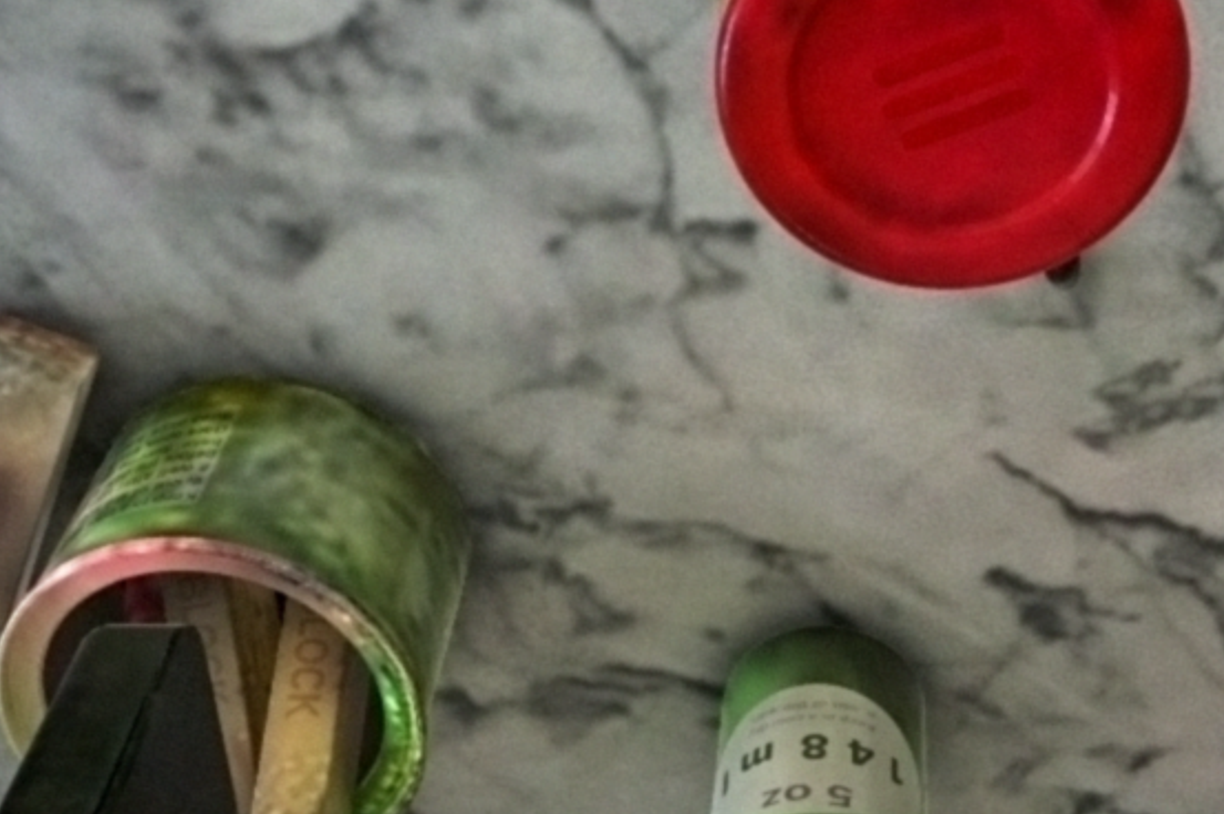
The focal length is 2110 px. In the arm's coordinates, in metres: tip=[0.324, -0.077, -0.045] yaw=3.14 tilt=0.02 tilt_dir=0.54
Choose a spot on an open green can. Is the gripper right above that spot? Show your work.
Open green can: at (273, 503)
Going straight down, the gripper lands at: (834, 256)
Gap right in the image ~ -0.119 m
Gap up in the image ~ -0.159 m
Image right, in the arm's axes = (cos(yaw), sin(yaw)) = (cos(3.14), sin(3.14)) = (-1.000, 0.002)
Image up, in the arm's axes = (-sin(yaw), cos(yaw)) = (-0.002, -1.000)
Move = gap right * image right + gap up * image up = -0.119 * (-1.000, 0.002) + (-0.159) * (-0.002, -1.000) = (0.119, 0.159) m
Goal = tip + move = (0.324, -0.077) + (0.119, 0.159) = (0.443, 0.082) m
Length of the move = sqrt(0.119**2 + 0.159**2) = 0.199 m
Lined up (within 0.02 m)? 0.199 >= 0.02, so no
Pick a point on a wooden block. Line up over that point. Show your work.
Wooden block: at (1, 432)
Going straight down, the gripper lands at: (834, 256)
Gap right in the image ~ -0.185 m
Gap up in the image ~ -0.161 m
Image right, in the arm's axes = (cos(yaw), sin(yaw)) = (cos(3.14), sin(3.14)) = (-1.000, 0.002)
Image up, in the arm's axes = (-sin(yaw), cos(yaw)) = (-0.002, -1.000)
Move = gap right * image right + gap up * image up = -0.185 * (-1.000, 0.002) + (-0.161) * (-0.002, -1.000) = (0.185, 0.161) m
Goal = tip + move = (0.324, -0.077) + (0.185, 0.161) = (0.509, 0.084) m
Length of the move = sqrt(0.185**2 + 0.161**2) = 0.245 m
Lined up to begin with (within 0.02 m)? 0.245 >= 0.02, so no
